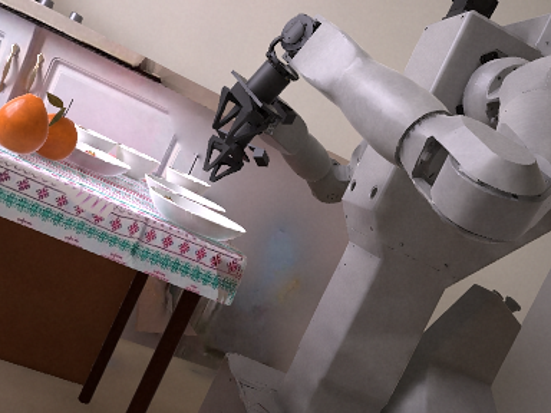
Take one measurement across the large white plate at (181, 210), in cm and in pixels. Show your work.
Actual size ~ 15.3 cm
Edges: (150, 195), (235, 237)
Size in the image = sqrt((235 - 150)**2 + (237 - 195)**2) = 95 px
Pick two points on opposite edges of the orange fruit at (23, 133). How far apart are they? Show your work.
Actual size ~ 8.4 cm
Edges: (12, 99), (30, 153)
Size in the image = sqrt((30 - 12)**2 + (153 - 99)**2) = 57 px
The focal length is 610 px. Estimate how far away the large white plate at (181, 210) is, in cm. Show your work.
Depth = focal length * actual size / size in the image = 610 * 15.3 / 95 = 98.2 cm
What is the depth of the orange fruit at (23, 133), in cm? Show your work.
Depth = focal length * actual size / size in the image = 610 * 8.4 / 57 = 89.9 cm
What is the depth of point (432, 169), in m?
0.773
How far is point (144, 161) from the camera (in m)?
1.324
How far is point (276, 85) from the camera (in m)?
1.026
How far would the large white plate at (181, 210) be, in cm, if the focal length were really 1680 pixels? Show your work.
Depth = focal length * actual size / size in the image = 1680 * 15.3 / 95 = 270.6 cm
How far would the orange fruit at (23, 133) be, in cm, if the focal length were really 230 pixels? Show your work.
Depth = focal length * actual size / size in the image = 230 * 8.4 / 57 = 33.9 cm
